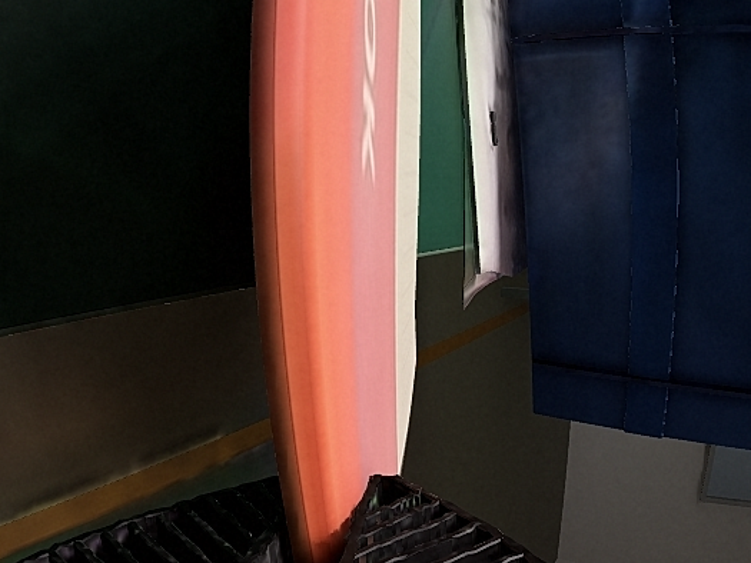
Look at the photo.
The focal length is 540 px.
> Determine which is closer to the fingertips between the blue bin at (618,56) and point (465,273).
Point (465,273).
> How big is the sideways gap from the hand to the printed sheet at (482,56), and which way?
0.035m right.
> What distance along the pointing axis separates the jaws from the printed sheet at (482,56)?
Around 0.213m.
